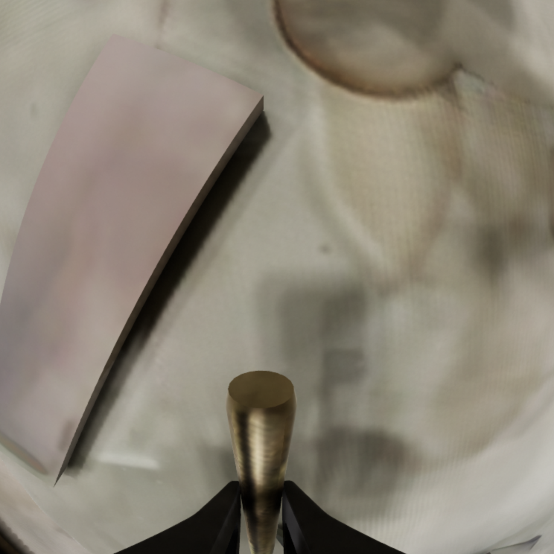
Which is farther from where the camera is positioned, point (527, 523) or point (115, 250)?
point (527, 523)

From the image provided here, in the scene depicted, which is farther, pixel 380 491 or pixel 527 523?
pixel 527 523

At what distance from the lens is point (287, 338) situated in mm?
135

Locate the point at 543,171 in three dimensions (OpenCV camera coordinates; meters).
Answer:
(0.133, -0.050, 0.122)

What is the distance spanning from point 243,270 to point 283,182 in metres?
0.037

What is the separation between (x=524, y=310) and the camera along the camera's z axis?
0.139 m

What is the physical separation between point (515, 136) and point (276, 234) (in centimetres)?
12.2

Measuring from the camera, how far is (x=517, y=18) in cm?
10.1

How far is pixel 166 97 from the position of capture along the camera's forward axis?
9.2 cm

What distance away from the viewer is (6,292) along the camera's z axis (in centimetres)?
10.5

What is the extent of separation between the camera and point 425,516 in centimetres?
17.6

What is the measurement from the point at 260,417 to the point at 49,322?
95mm

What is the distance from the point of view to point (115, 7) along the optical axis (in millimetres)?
96

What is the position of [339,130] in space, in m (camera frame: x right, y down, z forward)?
(0.024, -0.055, 0.115)

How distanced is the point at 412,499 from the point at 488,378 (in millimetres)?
94

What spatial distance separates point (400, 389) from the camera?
144 mm

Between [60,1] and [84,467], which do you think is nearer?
[60,1]
